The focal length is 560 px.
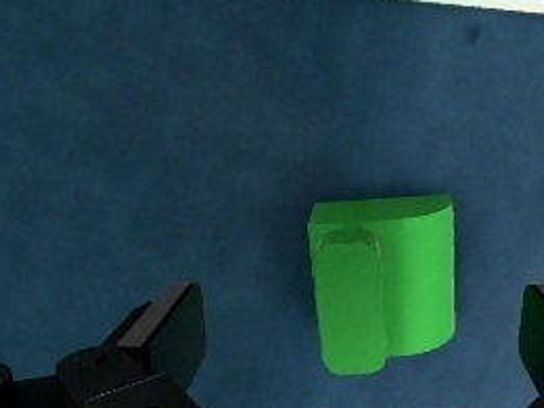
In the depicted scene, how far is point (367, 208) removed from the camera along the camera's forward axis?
243mm

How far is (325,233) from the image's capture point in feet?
0.741

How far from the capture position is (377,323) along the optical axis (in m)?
0.213

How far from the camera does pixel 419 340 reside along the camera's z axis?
0.232 meters

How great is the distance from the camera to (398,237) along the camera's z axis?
22.2cm

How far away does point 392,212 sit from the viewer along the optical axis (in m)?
0.231

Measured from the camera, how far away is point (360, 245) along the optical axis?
0.679 ft
